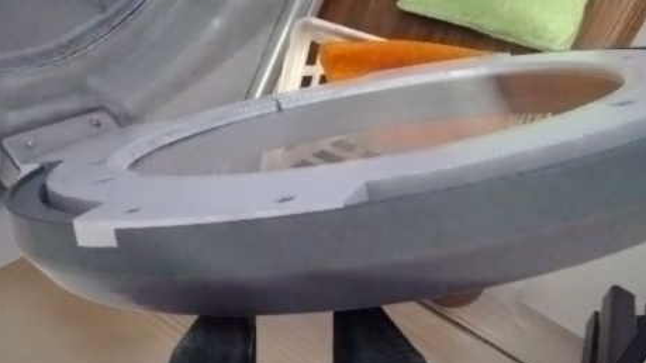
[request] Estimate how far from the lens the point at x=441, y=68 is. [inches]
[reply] Around 14.2 inches.
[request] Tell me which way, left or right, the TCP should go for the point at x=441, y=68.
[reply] Right.
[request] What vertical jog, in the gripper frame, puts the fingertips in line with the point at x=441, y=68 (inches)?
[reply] Up 1.6 inches.
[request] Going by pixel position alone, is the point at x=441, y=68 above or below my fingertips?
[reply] Above.
